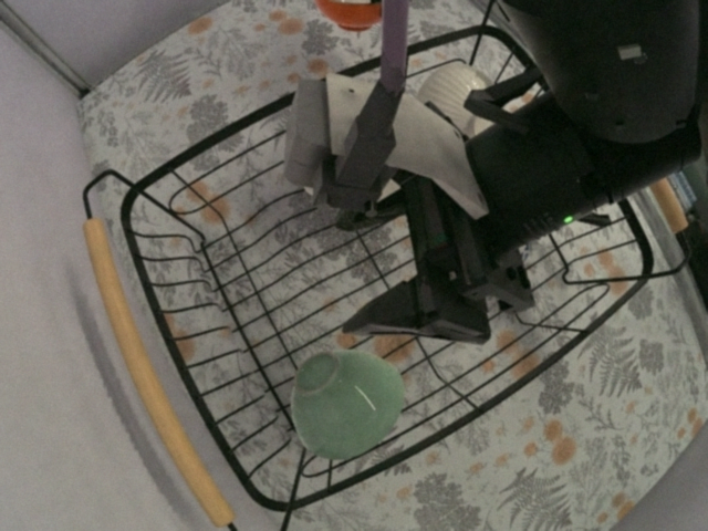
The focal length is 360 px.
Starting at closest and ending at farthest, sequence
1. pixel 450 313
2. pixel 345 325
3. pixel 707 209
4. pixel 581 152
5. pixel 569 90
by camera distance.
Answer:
1. pixel 569 90
2. pixel 581 152
3. pixel 450 313
4. pixel 345 325
5. pixel 707 209

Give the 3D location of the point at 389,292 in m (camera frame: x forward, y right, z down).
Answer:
(0.157, 0.016, 0.012)

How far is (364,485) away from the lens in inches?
14.90

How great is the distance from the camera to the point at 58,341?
9.09 inches

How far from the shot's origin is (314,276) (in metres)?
0.417

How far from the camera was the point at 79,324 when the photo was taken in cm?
27.2

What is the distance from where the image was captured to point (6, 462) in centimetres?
11.8

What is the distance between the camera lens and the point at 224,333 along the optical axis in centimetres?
40.7

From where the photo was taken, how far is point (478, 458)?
0.382m

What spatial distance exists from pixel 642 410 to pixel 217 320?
626 millimetres

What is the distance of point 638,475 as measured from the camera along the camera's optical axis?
1.203 ft

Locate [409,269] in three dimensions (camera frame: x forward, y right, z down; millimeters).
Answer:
(418, 66, 5)

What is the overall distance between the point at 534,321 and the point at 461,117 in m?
0.263

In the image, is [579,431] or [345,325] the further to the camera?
[579,431]

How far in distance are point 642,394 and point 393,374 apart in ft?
1.362

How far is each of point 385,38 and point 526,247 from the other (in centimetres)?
33.5

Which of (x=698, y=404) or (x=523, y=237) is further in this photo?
(x=698, y=404)

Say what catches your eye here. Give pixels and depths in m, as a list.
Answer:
- light green container [335,418]: 0.278 m
- black wire dish rack [177,439]: 0.199 m
